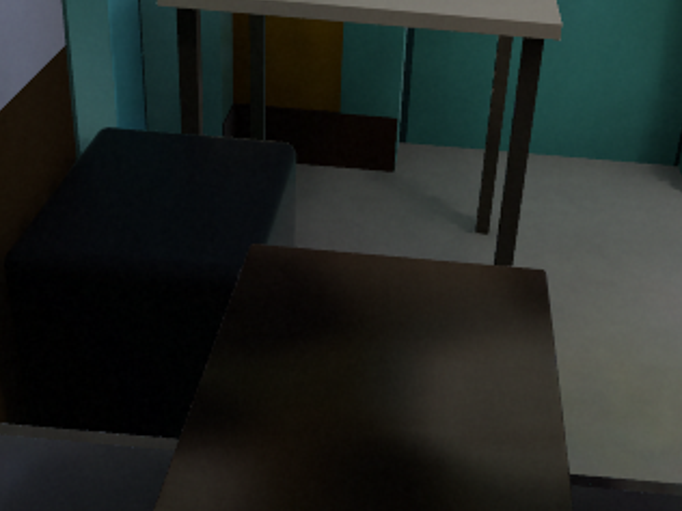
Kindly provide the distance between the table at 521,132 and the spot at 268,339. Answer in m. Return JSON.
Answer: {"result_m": 1.14}
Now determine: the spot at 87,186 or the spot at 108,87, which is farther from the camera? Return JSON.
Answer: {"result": "spot at 108,87"}
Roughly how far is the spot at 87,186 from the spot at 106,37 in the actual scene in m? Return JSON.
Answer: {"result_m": 0.32}
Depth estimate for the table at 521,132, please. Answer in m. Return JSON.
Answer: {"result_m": 1.61}
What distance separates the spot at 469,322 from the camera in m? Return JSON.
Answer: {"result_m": 0.56}
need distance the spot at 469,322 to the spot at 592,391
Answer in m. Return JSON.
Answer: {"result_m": 1.42}
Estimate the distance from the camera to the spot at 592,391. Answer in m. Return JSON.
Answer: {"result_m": 1.91}
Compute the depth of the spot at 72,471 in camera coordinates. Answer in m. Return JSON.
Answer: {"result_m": 0.69}
